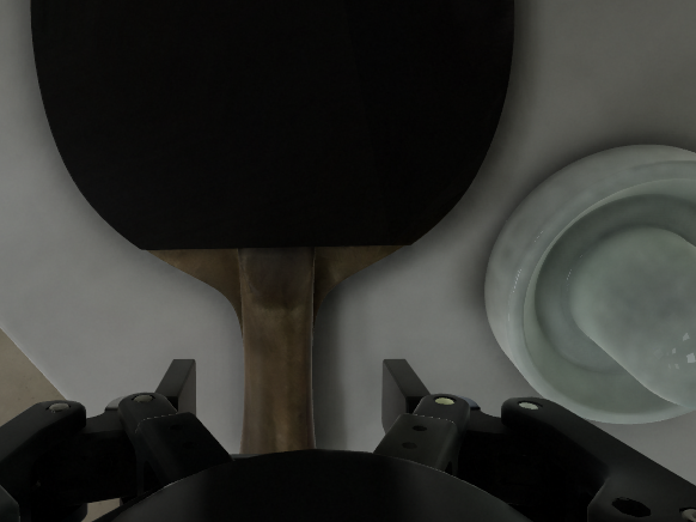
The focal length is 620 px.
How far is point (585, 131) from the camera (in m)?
0.216
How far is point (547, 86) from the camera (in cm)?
21.1
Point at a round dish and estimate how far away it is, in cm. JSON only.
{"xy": [670, 302], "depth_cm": 18.1}
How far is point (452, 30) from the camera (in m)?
0.195
